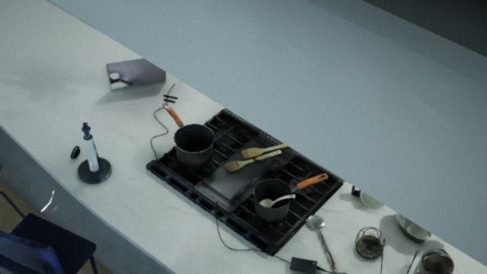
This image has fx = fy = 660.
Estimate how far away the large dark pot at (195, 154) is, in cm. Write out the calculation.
Real size ≈ 17.5 cm
Edge pixels: (173, 137), (208, 127)
Size in the image = √((208 − 173)² + (137 − 127)²) = 36 px
Distance = focal length × real size / size in the image = 660 × 17.5 / 36 = 320.8 cm
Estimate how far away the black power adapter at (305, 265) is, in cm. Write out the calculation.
Real size ≈ 10.9 cm
Edge pixels: (290, 263), (316, 267)
Size in the image = √((316 − 290)² + (267 − 263)²) = 26 px
Distance = focal length × real size / size in the image = 660 × 10.9 / 26 = 276.7 cm
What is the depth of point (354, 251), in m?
2.879
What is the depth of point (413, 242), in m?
2.920
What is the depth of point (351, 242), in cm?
291.3
